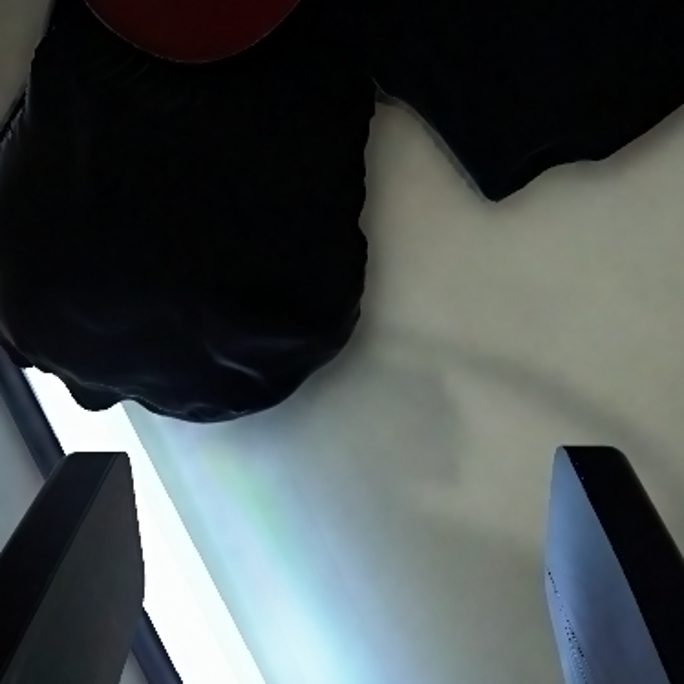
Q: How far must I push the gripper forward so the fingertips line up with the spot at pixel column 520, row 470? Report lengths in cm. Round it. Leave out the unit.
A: 14
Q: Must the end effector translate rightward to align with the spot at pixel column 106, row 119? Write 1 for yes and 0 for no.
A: 0
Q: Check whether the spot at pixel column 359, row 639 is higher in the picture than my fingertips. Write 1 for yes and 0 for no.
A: 0
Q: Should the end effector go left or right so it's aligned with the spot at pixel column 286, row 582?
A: left
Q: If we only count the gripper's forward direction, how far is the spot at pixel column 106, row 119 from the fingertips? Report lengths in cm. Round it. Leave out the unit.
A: 17
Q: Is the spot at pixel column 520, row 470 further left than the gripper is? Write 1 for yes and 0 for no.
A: 0
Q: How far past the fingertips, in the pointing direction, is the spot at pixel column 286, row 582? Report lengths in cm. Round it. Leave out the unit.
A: 21
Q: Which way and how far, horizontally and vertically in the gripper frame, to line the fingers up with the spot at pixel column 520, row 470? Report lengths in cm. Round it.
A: 6 right and 10 down
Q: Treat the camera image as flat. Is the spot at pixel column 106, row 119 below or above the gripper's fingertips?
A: above
